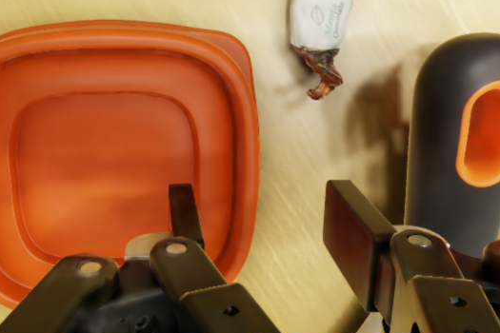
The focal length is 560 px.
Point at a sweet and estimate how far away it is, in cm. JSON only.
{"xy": [330, 13], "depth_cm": 18.7}
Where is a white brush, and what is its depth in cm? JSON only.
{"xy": [465, 206], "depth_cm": 18.7}
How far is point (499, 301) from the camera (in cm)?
12.0
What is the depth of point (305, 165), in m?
0.22
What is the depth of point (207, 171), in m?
0.21
